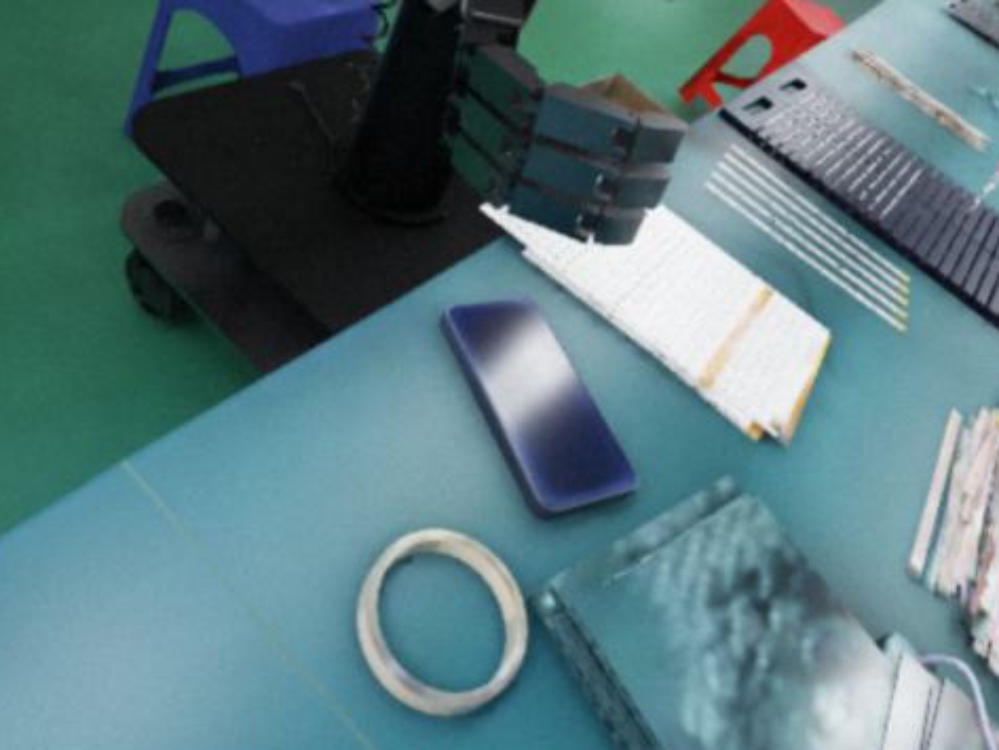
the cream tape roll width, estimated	8.7cm.
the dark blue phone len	15.9cm.
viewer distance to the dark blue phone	54.9cm.
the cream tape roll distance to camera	42.4cm.
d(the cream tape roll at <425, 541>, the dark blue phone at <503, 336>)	16.8cm.
